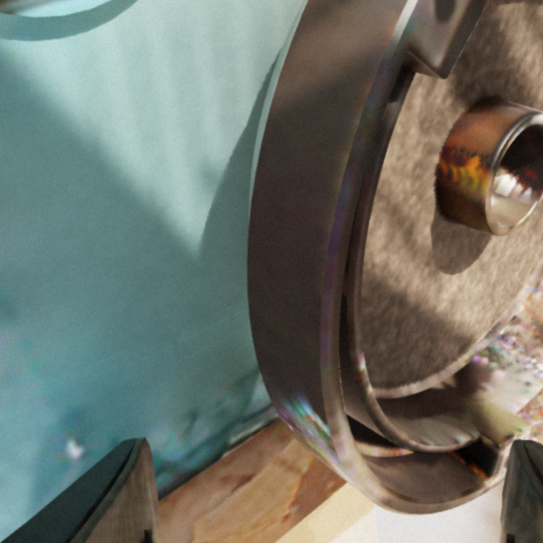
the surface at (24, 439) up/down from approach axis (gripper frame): 36 mm down
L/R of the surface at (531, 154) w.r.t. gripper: Right
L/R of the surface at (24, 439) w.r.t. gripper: Left
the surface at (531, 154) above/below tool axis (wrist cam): 1 mm up
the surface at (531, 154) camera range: 210 mm
